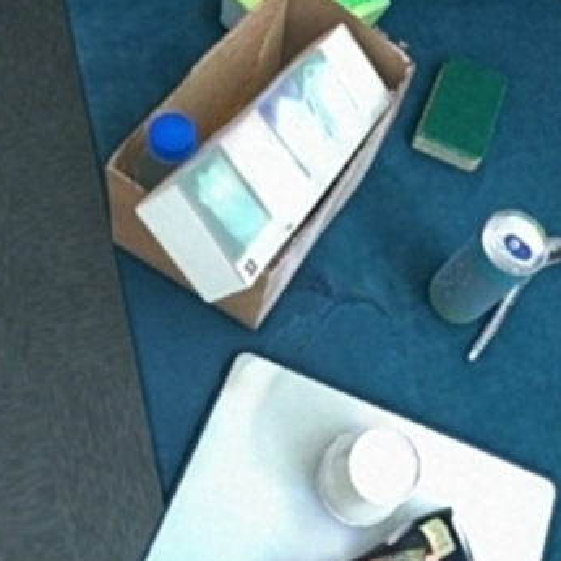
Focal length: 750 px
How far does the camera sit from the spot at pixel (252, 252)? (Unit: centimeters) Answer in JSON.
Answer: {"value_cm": 45.5}
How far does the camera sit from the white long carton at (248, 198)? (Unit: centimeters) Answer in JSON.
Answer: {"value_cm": 46.5}
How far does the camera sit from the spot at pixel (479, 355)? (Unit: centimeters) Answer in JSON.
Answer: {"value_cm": 66.7}
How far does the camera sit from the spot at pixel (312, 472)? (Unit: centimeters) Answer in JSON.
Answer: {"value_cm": 61.1}
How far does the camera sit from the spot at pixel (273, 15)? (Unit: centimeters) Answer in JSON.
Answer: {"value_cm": 60.9}
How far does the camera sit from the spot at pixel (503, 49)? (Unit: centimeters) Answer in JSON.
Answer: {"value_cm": 78.7}
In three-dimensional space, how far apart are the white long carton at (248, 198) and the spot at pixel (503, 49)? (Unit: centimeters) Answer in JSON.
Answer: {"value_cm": 46.4}
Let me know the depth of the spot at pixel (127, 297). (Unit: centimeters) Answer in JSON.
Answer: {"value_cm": 64.7}
